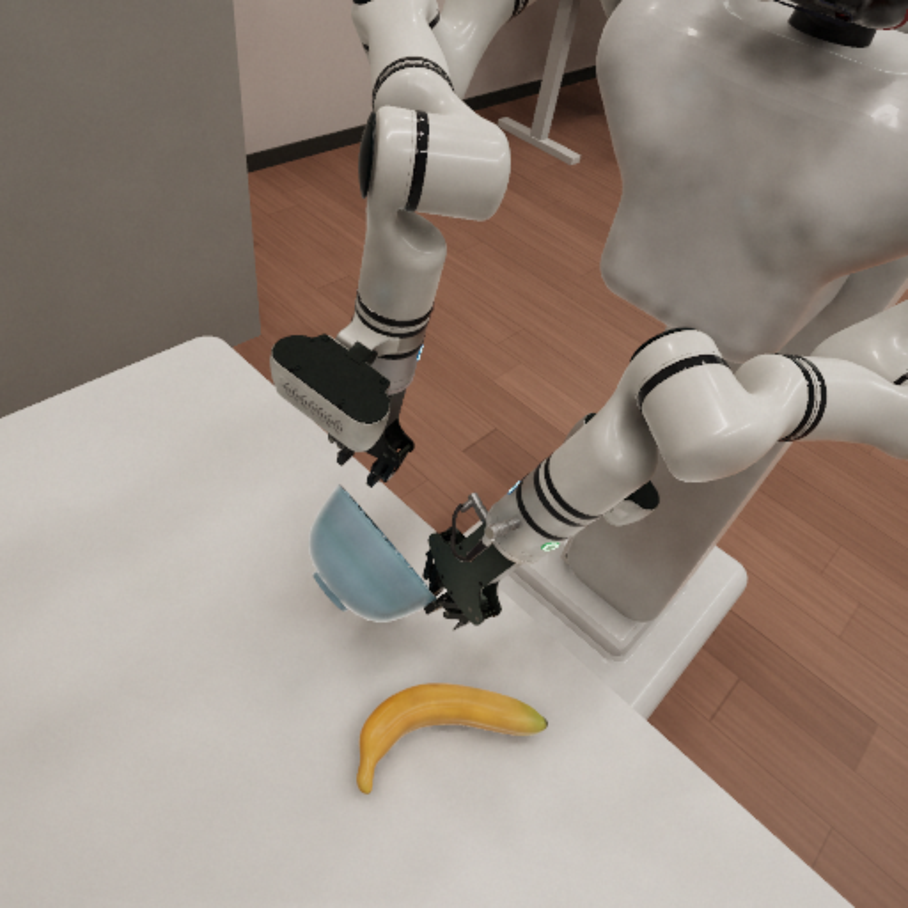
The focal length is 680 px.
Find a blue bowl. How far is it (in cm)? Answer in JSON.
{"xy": [383, 577], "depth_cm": 59.5}
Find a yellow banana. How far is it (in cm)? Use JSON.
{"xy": [520, 722], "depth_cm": 66.7}
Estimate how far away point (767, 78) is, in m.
0.528
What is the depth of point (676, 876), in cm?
62.8
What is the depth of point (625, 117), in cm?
60.6
